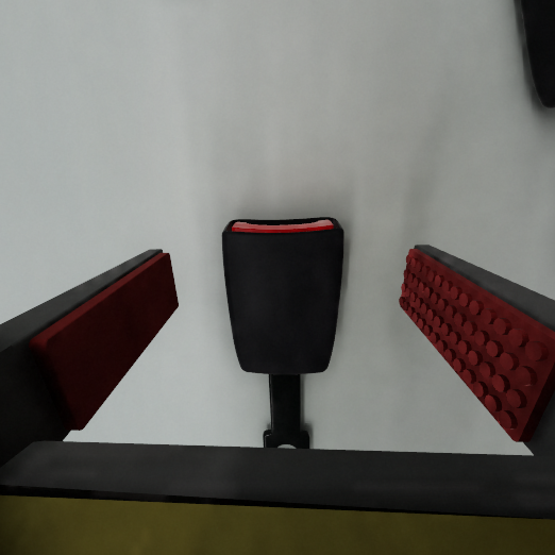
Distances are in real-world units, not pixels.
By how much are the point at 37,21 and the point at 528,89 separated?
0.207 metres

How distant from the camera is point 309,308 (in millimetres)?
117

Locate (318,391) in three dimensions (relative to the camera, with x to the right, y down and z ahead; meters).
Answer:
(0.024, 0.070, 0.166)

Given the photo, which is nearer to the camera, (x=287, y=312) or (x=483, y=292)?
(x=483, y=292)

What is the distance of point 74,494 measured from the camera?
0.92 inches

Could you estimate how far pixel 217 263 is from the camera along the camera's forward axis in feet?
0.475

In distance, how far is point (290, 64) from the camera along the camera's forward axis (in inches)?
4.77

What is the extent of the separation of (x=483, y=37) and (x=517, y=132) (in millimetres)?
40

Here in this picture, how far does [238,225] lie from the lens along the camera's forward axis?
4.54 inches

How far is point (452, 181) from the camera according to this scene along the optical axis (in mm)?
133

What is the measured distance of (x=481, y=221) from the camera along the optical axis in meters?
0.138

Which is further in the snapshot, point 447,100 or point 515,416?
point 447,100

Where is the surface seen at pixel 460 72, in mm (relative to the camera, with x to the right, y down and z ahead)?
(75, -84, 122)

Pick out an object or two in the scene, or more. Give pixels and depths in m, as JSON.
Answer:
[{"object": "black seat belt buckle", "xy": [269, 332], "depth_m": 0.122}]

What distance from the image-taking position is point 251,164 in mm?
132

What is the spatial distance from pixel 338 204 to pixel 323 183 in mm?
12

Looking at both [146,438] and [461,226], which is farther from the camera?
[146,438]
